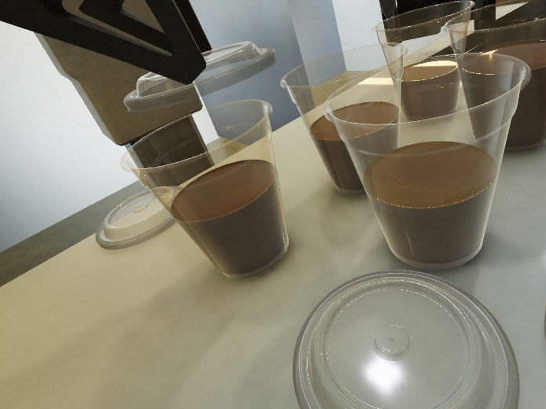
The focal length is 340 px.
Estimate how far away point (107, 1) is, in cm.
21.3
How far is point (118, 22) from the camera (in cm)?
21.9
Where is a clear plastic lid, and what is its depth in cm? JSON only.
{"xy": [232, 67], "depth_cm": 17.8}
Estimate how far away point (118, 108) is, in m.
0.553
